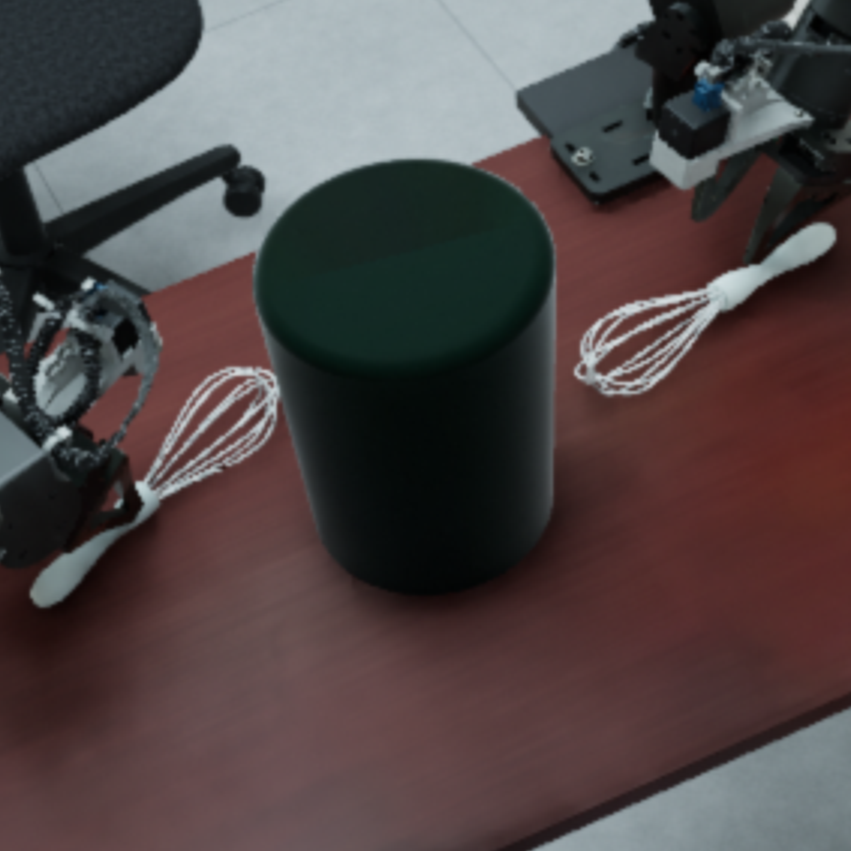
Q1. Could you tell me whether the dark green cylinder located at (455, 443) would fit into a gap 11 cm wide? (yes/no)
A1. No.

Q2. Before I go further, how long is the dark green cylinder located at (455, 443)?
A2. Around 25.4 cm.

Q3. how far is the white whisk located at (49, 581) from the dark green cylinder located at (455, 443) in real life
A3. Around 28.7 cm.

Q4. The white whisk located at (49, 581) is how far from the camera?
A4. Around 118.5 cm.

